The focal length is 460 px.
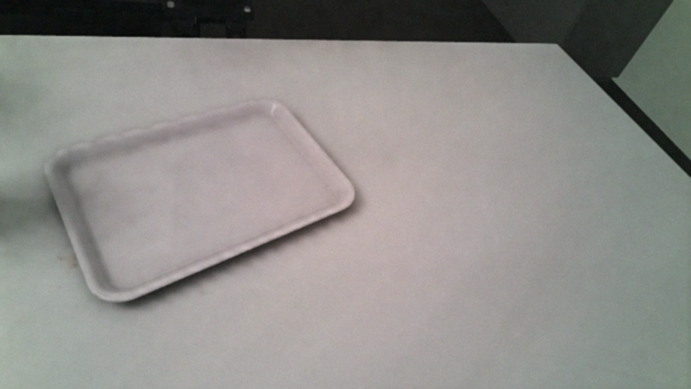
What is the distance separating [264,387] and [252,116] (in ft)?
1.04

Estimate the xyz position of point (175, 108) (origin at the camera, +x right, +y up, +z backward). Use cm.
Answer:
(-20.0, 10.1, -53.7)

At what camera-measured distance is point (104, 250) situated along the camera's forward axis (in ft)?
1.30

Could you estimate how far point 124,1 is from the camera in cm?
69.7

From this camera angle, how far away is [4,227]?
398 mm

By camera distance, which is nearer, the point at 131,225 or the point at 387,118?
the point at 131,225

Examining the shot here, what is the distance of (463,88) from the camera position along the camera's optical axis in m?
0.68

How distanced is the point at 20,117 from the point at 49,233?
16.8 cm

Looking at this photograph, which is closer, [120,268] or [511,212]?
[120,268]

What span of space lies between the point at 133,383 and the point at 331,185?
0.847 feet

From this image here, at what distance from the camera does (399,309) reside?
1.351 feet

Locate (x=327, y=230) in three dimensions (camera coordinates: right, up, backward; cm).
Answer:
(-1.9, -3.6, -45.7)

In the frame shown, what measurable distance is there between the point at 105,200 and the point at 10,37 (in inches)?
12.35

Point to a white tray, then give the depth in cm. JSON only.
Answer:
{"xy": [181, 200], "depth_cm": 44.6}

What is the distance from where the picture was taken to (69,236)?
1.267 ft

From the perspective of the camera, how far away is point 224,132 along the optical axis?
520 mm

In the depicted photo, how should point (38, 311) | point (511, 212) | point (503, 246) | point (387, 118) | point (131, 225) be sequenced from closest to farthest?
point (38, 311) < point (131, 225) < point (503, 246) < point (511, 212) < point (387, 118)

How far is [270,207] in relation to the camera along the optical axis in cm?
45.9
